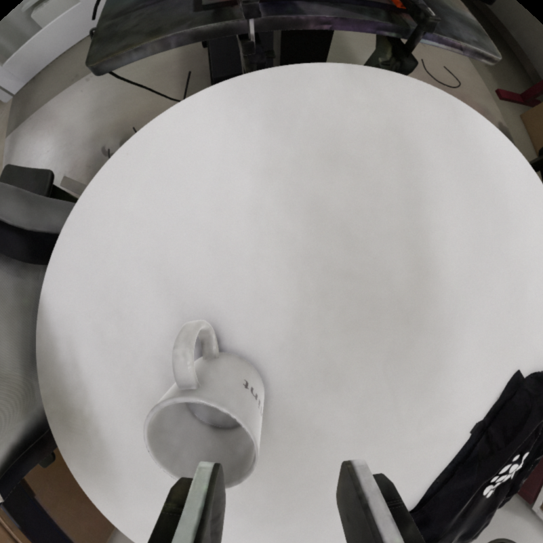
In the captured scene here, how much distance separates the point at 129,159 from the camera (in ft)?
0.784

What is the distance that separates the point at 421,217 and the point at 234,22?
298 mm

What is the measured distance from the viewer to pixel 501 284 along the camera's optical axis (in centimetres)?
24.0

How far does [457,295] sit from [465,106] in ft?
0.841

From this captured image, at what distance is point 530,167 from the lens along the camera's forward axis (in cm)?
24.1

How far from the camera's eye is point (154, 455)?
14.5 centimetres

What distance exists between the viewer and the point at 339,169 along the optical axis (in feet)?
0.787

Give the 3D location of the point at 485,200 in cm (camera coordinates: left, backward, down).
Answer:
(-25.6, -24.1, -9.2)

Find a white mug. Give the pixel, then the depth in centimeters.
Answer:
(208, 417), 23.1 centimeters

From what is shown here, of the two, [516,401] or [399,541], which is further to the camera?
[516,401]

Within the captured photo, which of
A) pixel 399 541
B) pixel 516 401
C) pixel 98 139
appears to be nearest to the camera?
pixel 399 541

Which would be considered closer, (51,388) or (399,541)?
(399,541)

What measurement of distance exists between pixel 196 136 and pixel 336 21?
0.224 metres

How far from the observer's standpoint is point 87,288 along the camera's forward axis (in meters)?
0.238

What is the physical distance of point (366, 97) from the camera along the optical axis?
0.240m

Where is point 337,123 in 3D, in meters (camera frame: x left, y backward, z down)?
(-0.067, -0.240, -0.154)

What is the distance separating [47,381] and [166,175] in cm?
30.2

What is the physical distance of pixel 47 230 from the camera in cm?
26.2
